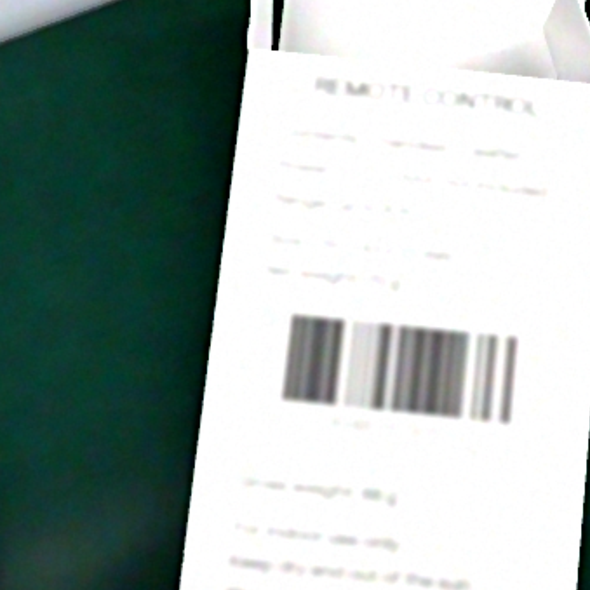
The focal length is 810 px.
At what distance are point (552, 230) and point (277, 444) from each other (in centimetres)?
5.5

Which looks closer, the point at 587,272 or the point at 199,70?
the point at 587,272

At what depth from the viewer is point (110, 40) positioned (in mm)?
169

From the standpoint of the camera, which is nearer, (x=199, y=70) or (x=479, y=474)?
(x=479, y=474)

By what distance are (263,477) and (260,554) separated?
0.038 feet

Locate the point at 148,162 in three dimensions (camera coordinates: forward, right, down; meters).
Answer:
(0.165, -0.028, -0.026)

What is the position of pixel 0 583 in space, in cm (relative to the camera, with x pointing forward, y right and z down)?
(16.0, -5.4, 5.4)

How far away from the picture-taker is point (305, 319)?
0.128 m

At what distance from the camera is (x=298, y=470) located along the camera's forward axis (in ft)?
0.413

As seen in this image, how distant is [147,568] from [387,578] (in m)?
0.054

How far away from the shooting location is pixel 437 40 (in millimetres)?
160

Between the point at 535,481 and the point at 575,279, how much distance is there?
0.032 meters

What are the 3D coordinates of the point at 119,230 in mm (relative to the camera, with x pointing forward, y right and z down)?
(164, -34, -13)

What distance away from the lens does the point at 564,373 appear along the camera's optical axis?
0.123 m

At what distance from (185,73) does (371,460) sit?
0.288 feet

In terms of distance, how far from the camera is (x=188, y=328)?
0.161 metres

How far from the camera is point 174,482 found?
0.518 ft

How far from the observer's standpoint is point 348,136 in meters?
0.131

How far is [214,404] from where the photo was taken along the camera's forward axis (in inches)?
5.06
